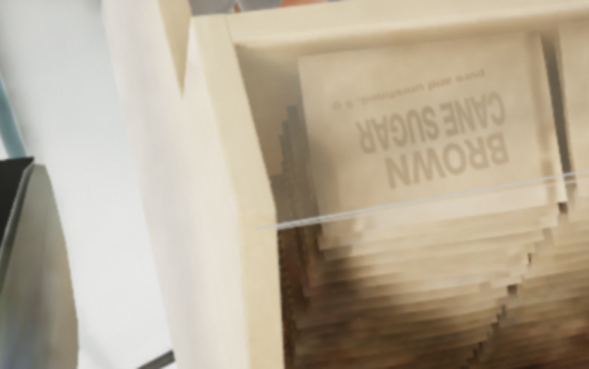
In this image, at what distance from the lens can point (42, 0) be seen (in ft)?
1.68

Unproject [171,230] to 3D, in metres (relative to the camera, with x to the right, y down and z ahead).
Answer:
(-0.038, 0.014, 0.413)

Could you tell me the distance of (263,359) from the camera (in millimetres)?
310

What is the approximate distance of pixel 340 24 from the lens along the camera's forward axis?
0.32 meters

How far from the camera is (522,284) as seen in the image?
1.316 ft

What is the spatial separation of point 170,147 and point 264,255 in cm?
9.6

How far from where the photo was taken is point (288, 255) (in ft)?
1.24

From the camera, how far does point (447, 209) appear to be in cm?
33.4

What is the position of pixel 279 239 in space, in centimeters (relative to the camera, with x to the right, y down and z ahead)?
(-0.4, 1.6, 39.8)

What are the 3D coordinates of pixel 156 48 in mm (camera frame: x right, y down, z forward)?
(-39, -39, 382)

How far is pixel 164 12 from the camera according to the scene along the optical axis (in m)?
0.36

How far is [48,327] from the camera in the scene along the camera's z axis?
0.313 feet

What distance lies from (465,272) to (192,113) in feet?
0.30

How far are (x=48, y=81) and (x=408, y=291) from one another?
0.799 ft

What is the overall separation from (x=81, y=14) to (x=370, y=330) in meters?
0.20

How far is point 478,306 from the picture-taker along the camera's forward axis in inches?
15.64
